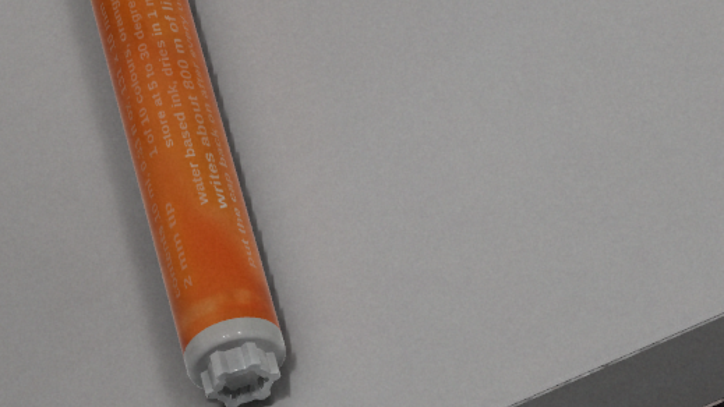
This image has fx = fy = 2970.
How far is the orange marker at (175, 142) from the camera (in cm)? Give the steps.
Physical size ~ 1.6 cm
Endpoints: (131, 154), (224, 130)
Size in the image = sqrt((224 - 131)**2 + (154 - 130)**2) = 96 px
Distance from the camera = focal length * physical size / size in the image = 2970 * 1.6 / 96 = 49.5 cm
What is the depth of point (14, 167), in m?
0.514
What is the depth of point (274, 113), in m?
0.501
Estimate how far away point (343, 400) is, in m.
0.464
